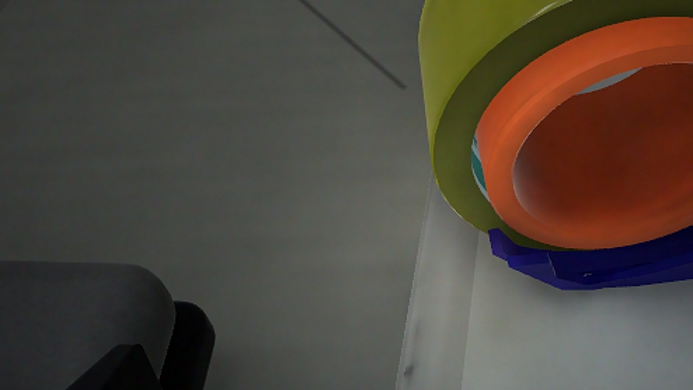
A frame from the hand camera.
The forward offset of the spot at pixel <521, 58> from the gripper's fingertips along the gripper's axis is 8.1cm.
To reach the spot at pixel <521, 58>, the hand has to go right.
